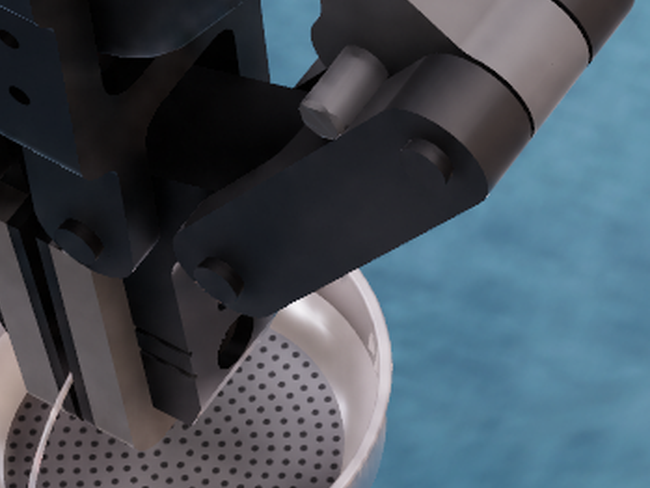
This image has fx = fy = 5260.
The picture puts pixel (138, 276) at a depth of 52.8 cm.
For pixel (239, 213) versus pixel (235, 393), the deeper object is pixel (235, 393).
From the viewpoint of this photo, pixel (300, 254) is 49.1 cm away.
